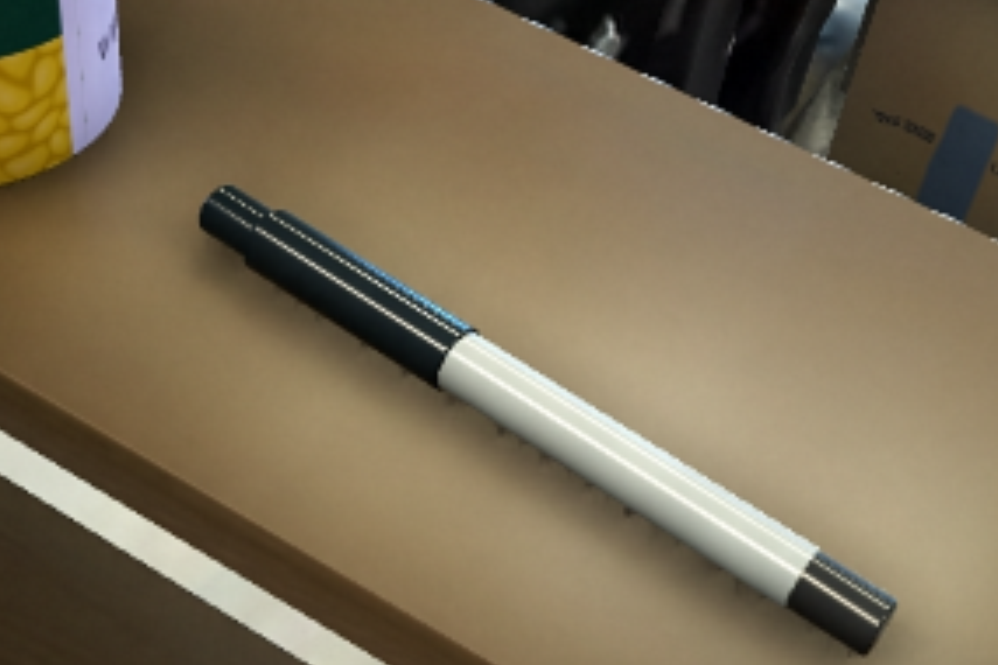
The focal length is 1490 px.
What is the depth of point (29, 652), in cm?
34.0
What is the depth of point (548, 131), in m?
0.31
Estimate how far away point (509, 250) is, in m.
0.28
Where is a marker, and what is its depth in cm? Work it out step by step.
Pixel: (499, 376)
Edge pixels: (448, 353), (882, 629)
Size in pixels = sqrt((882 - 448)**2 + (629 - 353)**2) = 514 px
Real size ~ 8.1 cm
Distance = focal length * real size / size in pixels = 1490 * 8.1 / 514 = 23.5 cm
